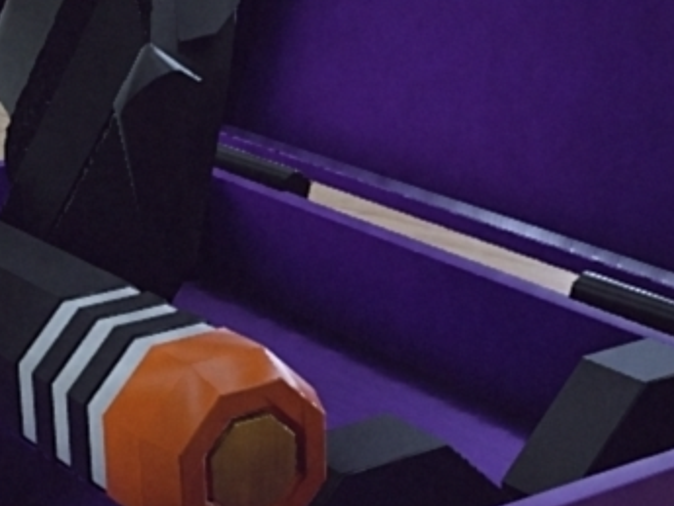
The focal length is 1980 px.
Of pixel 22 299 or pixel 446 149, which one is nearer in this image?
pixel 22 299

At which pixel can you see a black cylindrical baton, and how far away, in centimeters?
[43, 340], 22.5 centimeters

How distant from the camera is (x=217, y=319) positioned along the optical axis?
1.084ft

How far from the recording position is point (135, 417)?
8.10 inches

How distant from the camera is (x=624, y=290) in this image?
271 millimetres

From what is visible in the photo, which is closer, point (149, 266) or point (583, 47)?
point (149, 266)

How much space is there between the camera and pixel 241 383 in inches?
8.04

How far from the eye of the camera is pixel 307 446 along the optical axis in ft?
0.69

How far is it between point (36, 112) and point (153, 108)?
49 mm

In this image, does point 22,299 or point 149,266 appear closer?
point 22,299

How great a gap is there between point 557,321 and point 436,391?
0.093 ft

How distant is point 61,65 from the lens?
27.1cm

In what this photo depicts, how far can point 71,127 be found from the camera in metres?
0.27

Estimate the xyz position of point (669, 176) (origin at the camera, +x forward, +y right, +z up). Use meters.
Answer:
(0.293, 0.049, 0.011)

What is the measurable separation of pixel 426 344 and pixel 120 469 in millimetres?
102

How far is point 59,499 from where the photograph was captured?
0.859 ft

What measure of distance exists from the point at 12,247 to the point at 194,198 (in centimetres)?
2.4

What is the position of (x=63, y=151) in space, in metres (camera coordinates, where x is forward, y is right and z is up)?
(0.269, -0.037, 0.014)
